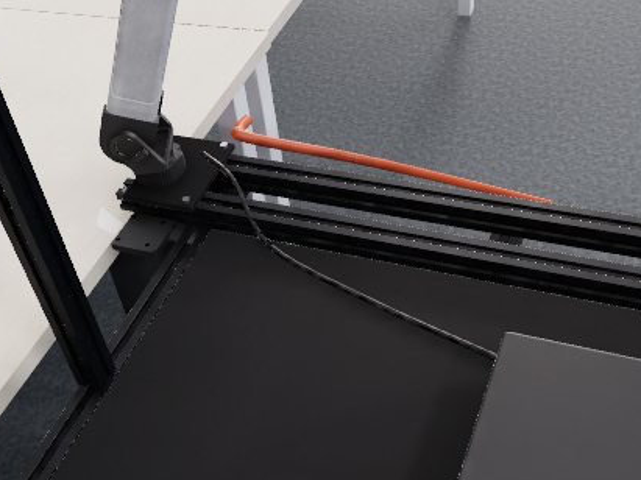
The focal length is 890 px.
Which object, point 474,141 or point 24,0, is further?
point 474,141

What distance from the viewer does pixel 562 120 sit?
7.662ft

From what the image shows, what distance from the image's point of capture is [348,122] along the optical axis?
2.43 meters

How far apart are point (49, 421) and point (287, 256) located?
102.4 centimetres

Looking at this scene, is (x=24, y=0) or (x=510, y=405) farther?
(x=24, y=0)

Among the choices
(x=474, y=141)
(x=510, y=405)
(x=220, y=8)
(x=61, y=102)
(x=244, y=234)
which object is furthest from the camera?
(x=474, y=141)

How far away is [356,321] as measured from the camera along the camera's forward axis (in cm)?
90.3

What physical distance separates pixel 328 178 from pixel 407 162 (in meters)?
1.25

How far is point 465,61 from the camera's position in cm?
257.7

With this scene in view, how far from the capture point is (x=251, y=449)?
80.2 centimetres

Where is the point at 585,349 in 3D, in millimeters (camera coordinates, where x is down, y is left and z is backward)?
(93, -223, -764)

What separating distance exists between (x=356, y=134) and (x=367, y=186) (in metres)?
1.37

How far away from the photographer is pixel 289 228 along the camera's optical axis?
3.241 ft

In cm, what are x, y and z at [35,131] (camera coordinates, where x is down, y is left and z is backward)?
(-15.0, 39.4, -121.5)

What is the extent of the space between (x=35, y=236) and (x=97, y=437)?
0.22m

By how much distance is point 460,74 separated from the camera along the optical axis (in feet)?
8.32

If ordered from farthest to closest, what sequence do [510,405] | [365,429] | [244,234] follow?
[244,234]
[365,429]
[510,405]

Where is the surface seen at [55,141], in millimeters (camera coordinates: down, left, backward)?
(-135, 359, -1194)

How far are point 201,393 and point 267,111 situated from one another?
72.9cm

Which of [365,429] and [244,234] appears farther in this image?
[244,234]

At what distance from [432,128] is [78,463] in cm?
171.7

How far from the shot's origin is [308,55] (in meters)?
2.69

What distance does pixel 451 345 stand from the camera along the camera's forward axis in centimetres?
87.0
